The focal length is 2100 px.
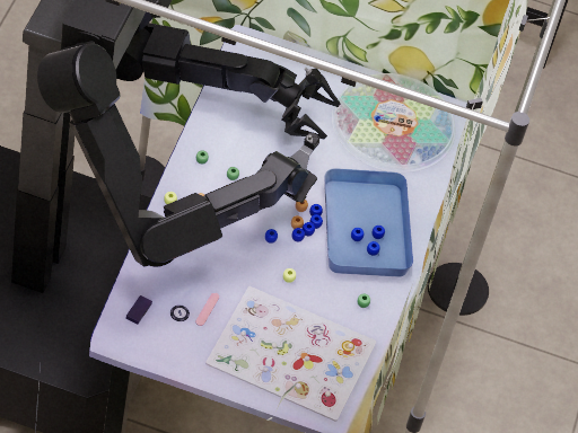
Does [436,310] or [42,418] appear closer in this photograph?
[42,418]

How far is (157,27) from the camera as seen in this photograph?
4.636m

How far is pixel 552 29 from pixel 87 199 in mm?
1946

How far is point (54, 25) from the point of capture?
13.978ft

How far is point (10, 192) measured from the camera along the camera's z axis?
5095 mm

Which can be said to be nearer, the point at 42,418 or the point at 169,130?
the point at 42,418

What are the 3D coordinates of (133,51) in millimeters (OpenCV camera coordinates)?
(-341, -363, 4602)

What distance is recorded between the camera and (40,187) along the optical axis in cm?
462.8

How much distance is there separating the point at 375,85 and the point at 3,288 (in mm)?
1847

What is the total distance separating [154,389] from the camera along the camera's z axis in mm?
5101

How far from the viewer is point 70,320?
488.9cm

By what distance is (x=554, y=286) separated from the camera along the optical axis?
17.928 feet

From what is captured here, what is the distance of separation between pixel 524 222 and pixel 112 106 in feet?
5.821

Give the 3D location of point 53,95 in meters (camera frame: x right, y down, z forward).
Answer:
(-0.457, -0.236, 4.073)

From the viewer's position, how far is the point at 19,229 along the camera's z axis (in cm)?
476.4

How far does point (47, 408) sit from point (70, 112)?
0.995 meters

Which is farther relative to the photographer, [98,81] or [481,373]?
[481,373]
